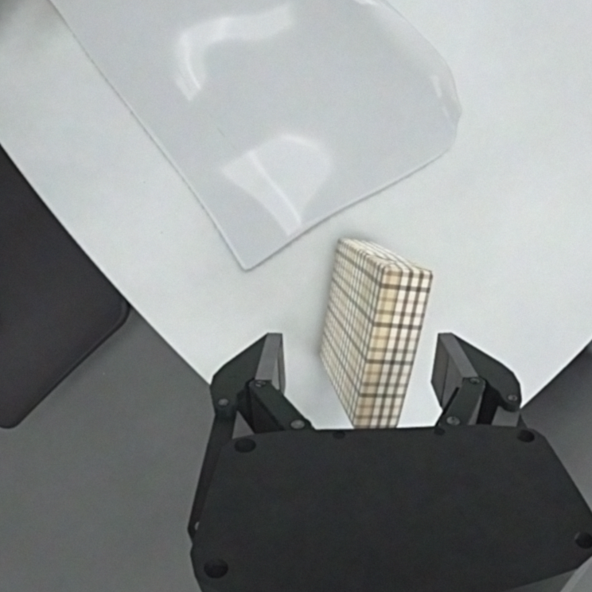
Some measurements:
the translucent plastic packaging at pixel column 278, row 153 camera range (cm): 28.1
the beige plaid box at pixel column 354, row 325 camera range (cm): 25.5
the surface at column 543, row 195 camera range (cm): 32.6
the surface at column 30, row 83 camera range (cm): 24.1
